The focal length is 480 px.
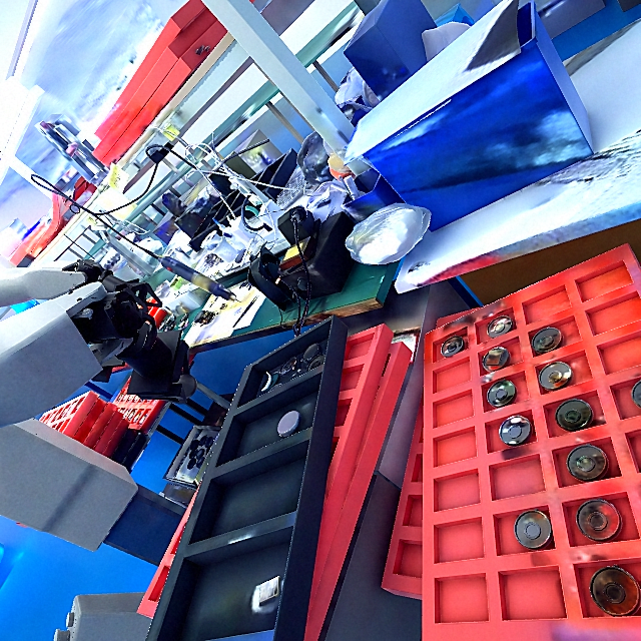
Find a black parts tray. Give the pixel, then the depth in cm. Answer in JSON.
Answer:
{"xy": [224, 561], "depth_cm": 66.8}

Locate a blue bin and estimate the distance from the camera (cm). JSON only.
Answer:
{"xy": [494, 85], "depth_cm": 68.6}

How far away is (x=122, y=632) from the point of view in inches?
43.79

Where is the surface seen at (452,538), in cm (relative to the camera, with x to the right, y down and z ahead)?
(17.1, 28.3, 62.3)

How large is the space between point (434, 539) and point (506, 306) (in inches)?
15.13

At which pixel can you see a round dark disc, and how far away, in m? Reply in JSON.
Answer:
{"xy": [608, 593], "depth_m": 0.467}

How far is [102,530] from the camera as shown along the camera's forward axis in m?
1.04

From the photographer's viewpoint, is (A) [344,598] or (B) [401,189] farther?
(B) [401,189]

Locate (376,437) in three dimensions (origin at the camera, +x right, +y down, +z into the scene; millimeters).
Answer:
(84, 177, 727)

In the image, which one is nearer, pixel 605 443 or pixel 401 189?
pixel 605 443

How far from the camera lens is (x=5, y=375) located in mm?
518

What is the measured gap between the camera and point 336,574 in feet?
2.04

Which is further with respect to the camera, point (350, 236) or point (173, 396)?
point (350, 236)

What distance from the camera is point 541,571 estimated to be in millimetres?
527

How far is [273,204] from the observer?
1.12m

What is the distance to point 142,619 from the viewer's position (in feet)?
3.73

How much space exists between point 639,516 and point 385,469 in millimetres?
364

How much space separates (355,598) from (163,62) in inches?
39.90

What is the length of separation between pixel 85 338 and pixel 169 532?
2.385 ft

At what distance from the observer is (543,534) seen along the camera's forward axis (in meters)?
0.54
